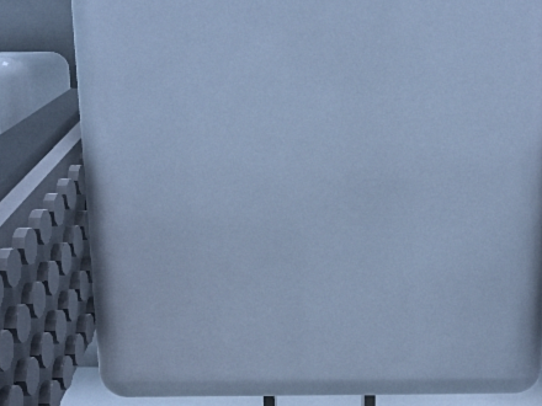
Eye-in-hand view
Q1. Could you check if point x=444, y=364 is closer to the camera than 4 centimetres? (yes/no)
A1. No.

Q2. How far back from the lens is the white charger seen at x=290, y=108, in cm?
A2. 7.8 centimetres.

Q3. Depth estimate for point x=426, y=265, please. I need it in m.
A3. 0.081 metres.

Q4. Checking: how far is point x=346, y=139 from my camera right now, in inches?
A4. It's about 3.1 inches away.

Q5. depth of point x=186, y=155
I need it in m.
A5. Maybe 0.080 metres.

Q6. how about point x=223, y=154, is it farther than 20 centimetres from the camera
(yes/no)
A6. No.

